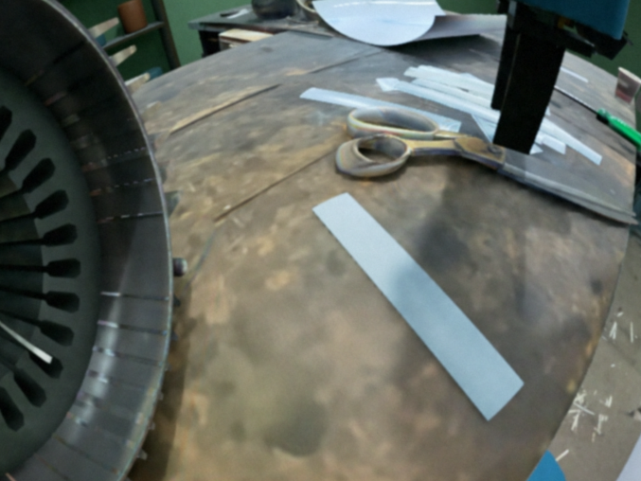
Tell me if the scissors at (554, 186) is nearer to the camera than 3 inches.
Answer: No
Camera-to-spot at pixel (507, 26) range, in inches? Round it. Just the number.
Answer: 5
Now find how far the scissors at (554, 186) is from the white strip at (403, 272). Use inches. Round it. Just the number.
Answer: 5
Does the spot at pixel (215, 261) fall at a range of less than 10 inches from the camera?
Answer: Yes
